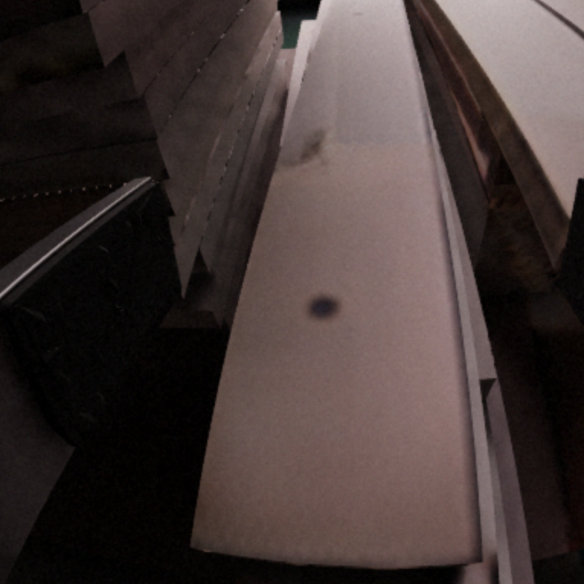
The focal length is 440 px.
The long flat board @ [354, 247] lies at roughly 4.9 inches from the camera.
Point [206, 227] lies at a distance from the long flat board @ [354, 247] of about 4.6 inches.
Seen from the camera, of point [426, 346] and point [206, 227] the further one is point [206, 227].
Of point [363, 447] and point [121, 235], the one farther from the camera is point [363, 447].
